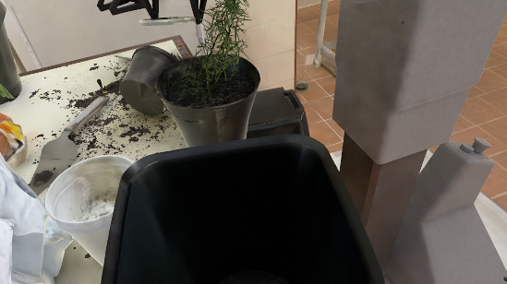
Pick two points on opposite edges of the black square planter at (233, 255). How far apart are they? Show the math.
Physical size: about 16.8 cm
Edge pixels: (102, 271), (369, 239)
Size in the image = sqrt((369 - 102)^2 + (271 - 239)^2) = 269 px
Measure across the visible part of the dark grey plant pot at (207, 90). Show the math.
Physical size: about 13.0 cm
Edge pixels: (158, 75), (254, 66)
Size in the image = sqrt((254 - 158)^2 + (75 - 66)^2) = 96 px
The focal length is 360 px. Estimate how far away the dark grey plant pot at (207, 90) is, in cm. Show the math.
Depth = focal length * physical size / size in the image = 360 * 13.0 / 96 = 48.8 cm
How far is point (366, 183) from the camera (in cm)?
73.5
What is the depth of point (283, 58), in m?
1.71
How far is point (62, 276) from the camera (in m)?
0.41
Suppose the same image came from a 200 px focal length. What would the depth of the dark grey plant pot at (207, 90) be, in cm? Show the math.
Depth = focal length * physical size / size in the image = 200 * 13.0 / 96 = 27.1 cm
